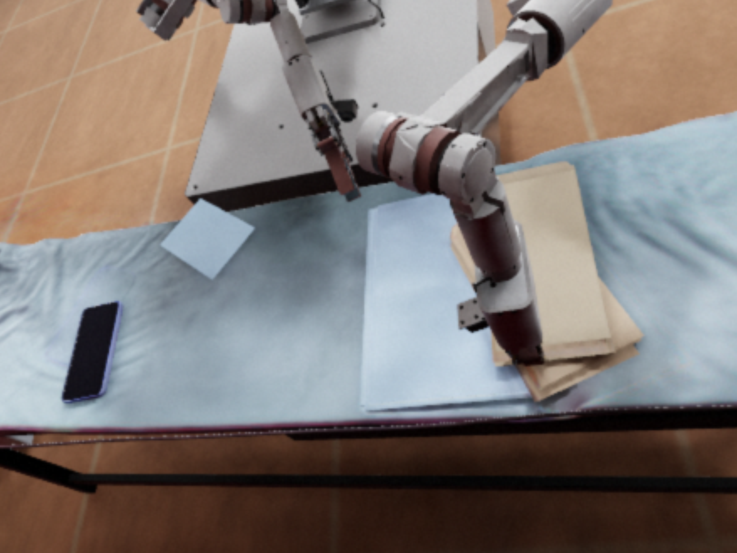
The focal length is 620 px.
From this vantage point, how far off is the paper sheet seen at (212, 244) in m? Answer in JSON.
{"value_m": 0.99}
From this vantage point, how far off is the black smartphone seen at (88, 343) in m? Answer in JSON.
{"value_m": 0.96}
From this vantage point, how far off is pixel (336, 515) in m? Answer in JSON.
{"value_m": 1.16}
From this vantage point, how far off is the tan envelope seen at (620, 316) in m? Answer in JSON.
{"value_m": 0.68}
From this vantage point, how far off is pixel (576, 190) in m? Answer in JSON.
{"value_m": 0.76}
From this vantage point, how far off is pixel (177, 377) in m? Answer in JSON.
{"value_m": 0.88}
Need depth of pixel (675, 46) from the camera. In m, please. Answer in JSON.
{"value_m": 1.41}
